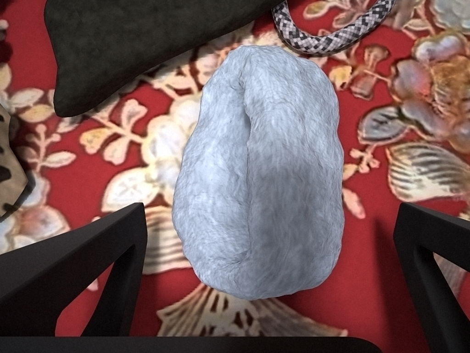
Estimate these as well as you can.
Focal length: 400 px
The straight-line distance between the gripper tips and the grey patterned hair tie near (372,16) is 10 cm.
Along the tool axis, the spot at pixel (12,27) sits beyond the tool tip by 8 cm.
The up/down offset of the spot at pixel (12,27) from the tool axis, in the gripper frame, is 5 cm up.
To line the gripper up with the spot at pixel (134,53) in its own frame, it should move 5 cm left and 4 cm up.
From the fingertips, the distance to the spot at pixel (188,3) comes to 9 cm.
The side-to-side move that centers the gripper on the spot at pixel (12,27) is 11 cm left.
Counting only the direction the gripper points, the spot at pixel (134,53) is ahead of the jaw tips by 5 cm.
